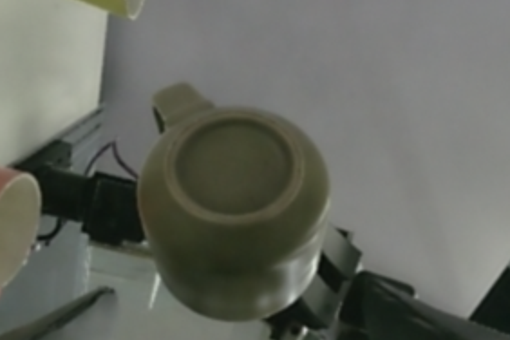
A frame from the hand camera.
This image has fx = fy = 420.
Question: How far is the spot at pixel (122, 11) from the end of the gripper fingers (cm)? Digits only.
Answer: 35.0

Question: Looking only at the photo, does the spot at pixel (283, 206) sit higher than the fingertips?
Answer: yes

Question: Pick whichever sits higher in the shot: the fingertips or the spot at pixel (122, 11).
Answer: the spot at pixel (122, 11)

